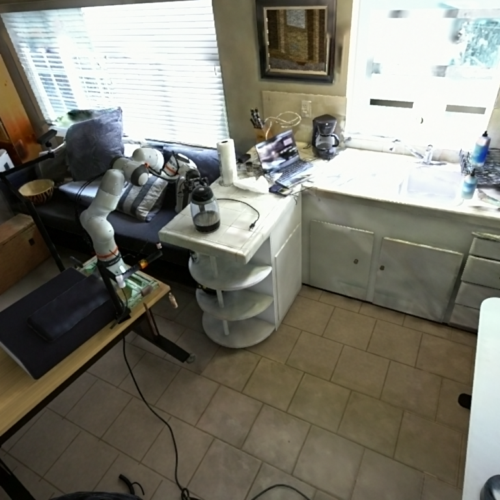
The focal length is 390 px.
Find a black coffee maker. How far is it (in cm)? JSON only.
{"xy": [322, 125], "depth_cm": 266.9}
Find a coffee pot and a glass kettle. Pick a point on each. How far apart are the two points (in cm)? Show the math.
Coffee pot: pixel (321, 141), depth ~ 274.9 cm
Glass kettle: pixel (202, 221), depth ~ 213.3 cm
Gap in the image plane ~ 97.2 cm
Depth gap = 274.9 - 213.3 = 61.6 cm
Total distance = sqrt(gap in the image plane**2 + depth gap**2) = sqrt(97.2**2 + 61.6**2) = 115.1 cm
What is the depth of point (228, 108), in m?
3.19
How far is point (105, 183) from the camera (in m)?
1.92
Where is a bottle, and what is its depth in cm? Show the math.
Position in the image: (480, 142)
Opposite edges: (475, 165), (486, 130)
Apparent span = sqrt((486 - 475)**2 + (165 - 130)**2) = 37 px
Real span ~ 21.4 cm
Distance from the camera = focal length * real span / apparent span = 390 * 21.4 / 37 = 225.6 cm
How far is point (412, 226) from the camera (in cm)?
234.8
